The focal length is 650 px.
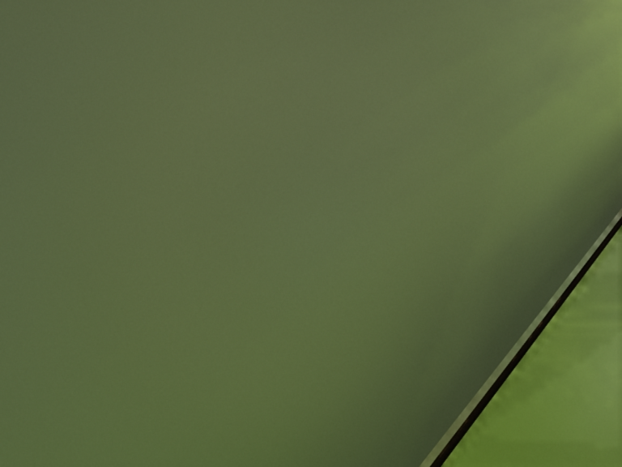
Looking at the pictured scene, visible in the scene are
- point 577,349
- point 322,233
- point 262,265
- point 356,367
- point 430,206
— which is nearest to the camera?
point 262,265

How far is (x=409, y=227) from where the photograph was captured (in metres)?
0.296

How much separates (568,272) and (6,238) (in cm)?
45.1

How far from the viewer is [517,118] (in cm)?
37.0

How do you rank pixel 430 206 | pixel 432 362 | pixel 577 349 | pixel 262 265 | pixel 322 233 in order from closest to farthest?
pixel 262 265 < pixel 322 233 < pixel 430 206 < pixel 432 362 < pixel 577 349

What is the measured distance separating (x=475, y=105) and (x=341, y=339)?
0.140m

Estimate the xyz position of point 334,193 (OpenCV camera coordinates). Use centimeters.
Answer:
(0.9, -1.5, 24.5)

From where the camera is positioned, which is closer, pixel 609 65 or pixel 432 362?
pixel 432 362

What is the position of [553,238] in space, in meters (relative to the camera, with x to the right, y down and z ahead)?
(0.174, 0.004, 0.463)

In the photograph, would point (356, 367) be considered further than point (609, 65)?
No

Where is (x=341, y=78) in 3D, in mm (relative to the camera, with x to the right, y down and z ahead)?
(11, -56, 235)

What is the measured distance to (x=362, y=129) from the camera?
252 mm

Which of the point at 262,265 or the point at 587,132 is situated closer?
the point at 262,265

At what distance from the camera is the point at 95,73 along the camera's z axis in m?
0.159

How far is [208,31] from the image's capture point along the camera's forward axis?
184 mm

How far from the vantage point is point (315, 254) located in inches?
9.59

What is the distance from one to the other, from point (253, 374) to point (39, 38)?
0.432 ft

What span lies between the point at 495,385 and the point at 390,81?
0.239 m

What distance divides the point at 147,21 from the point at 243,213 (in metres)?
0.067

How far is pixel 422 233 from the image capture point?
0.307 m

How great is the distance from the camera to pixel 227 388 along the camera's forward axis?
0.220 meters

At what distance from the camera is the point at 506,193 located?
378 mm

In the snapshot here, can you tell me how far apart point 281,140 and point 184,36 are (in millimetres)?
52
